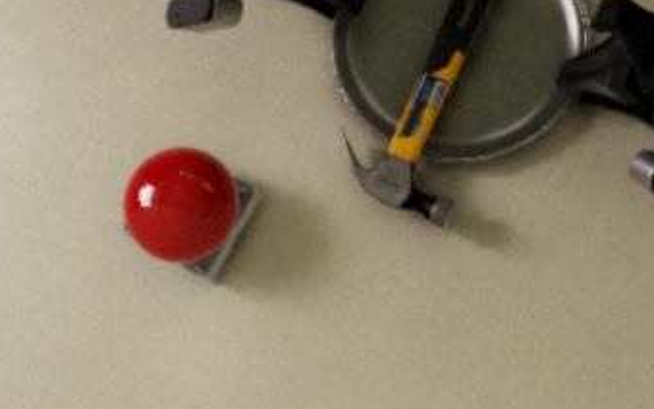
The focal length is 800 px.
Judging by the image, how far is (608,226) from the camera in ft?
2.003

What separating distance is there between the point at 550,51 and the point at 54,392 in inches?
18.93

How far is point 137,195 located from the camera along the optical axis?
0.589 metres

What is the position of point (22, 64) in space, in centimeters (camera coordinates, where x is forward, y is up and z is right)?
(70.4, 12.5, -27.2)

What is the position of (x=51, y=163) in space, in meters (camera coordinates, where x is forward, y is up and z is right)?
(0.679, 0.036, -0.238)

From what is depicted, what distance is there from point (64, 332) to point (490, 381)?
34.0cm

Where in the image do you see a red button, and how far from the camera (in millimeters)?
[188, 222], 580 millimeters

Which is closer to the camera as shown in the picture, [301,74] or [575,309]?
[575,309]

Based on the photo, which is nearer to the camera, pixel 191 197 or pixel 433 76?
pixel 191 197

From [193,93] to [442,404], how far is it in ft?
1.063

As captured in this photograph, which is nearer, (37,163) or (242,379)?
(242,379)

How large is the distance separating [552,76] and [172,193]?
1.013 feet

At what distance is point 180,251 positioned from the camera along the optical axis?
589 millimetres

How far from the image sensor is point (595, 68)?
569 millimetres

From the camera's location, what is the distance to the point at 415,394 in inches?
23.60

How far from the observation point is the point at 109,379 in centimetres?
63.0

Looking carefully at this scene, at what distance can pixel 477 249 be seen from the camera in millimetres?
618

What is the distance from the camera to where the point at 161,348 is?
0.631 m
